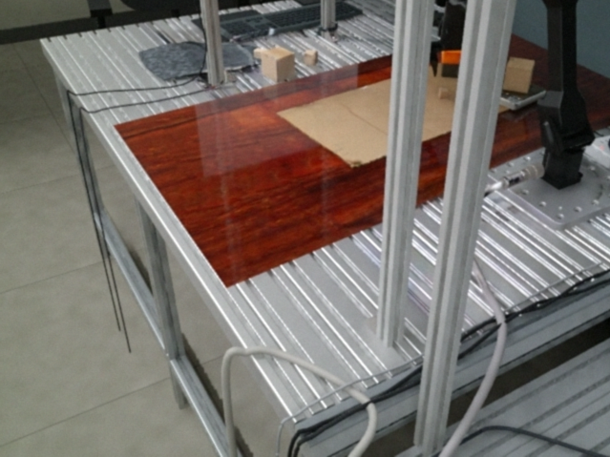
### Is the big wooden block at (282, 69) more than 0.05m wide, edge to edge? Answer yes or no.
yes

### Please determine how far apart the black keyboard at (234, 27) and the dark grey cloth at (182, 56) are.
0.24m

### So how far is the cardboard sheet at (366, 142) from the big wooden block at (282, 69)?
0.38m

